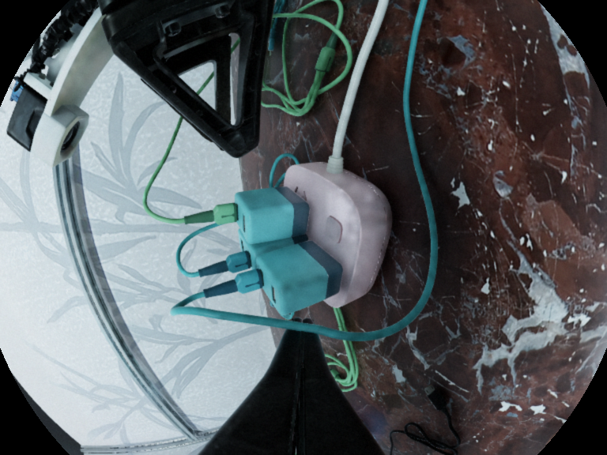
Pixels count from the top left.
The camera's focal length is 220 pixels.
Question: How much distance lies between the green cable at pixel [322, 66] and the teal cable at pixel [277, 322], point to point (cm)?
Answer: 17.1 cm

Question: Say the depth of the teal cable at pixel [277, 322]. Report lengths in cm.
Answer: 8.0 cm

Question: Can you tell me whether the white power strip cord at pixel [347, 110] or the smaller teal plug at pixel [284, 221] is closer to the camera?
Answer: The white power strip cord

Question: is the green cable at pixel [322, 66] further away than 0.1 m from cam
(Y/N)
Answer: Y

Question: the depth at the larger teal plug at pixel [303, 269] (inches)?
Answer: 5.3 in

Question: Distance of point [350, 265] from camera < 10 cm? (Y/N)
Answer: N

